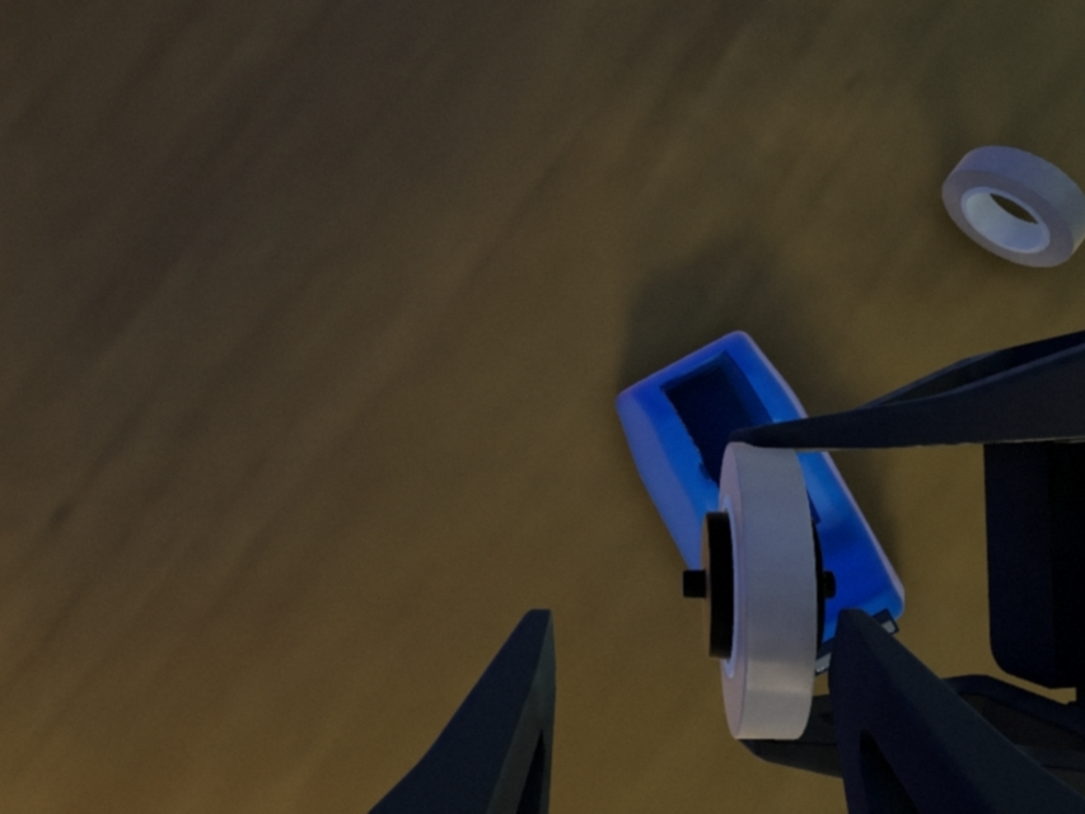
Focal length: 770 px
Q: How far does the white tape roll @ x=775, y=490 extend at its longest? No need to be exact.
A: 4cm
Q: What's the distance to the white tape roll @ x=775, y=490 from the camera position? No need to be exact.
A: 12cm
